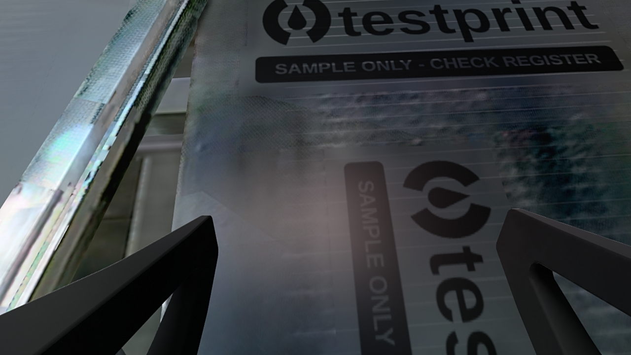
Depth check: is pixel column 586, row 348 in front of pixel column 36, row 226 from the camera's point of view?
Yes
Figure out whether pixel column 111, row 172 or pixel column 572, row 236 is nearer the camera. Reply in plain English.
In the comparison between pixel column 572, row 236 and pixel column 111, row 172, the closer to the camera is pixel column 572, row 236.
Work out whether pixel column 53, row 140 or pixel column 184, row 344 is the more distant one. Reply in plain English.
Comparing pixel column 53, row 140 with pixel column 184, row 344, the object at greater depth is pixel column 53, row 140.
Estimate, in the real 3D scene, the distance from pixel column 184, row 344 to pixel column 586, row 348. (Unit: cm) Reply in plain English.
In the real scene, pixel column 184, row 344 and pixel column 586, row 348 are separated by 8.8 cm, point to point.
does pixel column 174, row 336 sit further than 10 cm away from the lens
No
